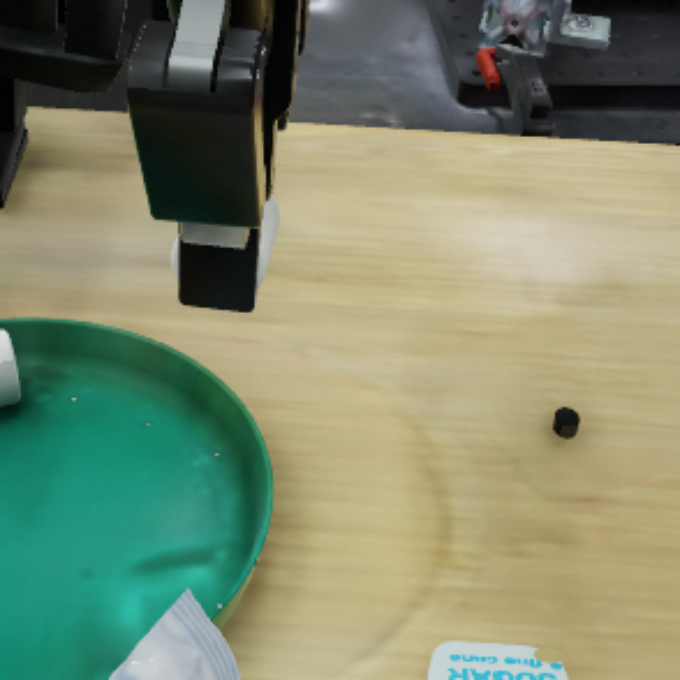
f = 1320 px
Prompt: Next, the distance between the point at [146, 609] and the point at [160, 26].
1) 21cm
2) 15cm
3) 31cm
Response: 1

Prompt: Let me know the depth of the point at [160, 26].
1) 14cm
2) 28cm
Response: 2

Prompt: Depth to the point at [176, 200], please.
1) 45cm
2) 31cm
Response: 2

